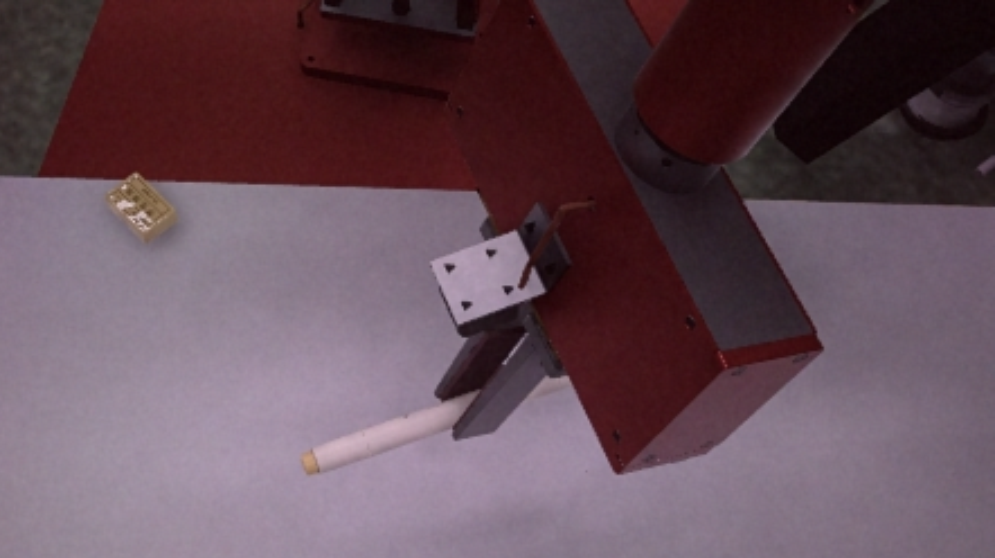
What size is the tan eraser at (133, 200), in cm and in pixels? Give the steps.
True size ≈ 3.6 cm
Edges: (117, 184), (164, 231)
Size in the image = √((164 - 117)² + (231 - 184)²) = 66 px
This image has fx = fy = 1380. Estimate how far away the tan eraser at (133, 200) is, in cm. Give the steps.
Depth = focal length × true size / size in the image = 1380 × 3.6 / 66 = 75.3 cm
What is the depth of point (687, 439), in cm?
46.6
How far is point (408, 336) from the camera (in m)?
0.700
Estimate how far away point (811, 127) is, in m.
1.444
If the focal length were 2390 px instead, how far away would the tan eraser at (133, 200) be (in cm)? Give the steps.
Depth = focal length × true size / size in the image = 2390 × 3.6 / 66 = 130.4 cm
